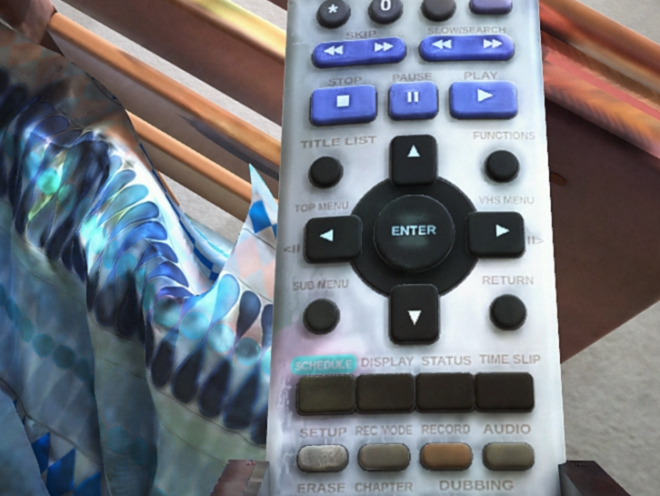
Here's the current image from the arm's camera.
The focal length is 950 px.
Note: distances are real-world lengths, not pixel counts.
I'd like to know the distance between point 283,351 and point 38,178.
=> Straight line: 0.547 metres.
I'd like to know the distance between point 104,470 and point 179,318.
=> Straight line: 0.152 metres.
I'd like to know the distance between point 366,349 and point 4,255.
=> Straight line: 0.618 metres.
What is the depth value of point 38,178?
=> It's about 0.671 metres away.
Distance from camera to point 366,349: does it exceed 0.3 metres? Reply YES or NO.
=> NO
